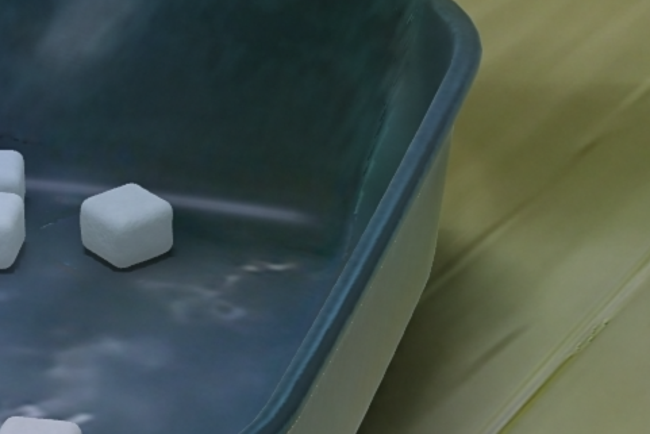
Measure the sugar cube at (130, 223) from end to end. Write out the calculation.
Real span: about 2.2 cm
Opposite edges: (82, 241), (171, 209)
Apparent span = sqrt((171 - 82)^2 + (241 - 209)^2) = 95 px
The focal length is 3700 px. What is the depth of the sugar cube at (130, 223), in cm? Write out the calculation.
Distance = focal length * real span / apparent span = 3700 * 2.2 / 95 = 85.7 cm
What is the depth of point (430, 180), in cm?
76.6
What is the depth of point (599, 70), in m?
0.924
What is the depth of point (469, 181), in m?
0.868
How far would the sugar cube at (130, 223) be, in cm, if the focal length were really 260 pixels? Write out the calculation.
Distance = focal length * real span / apparent span = 260 * 2.2 / 95 = 6.0 cm
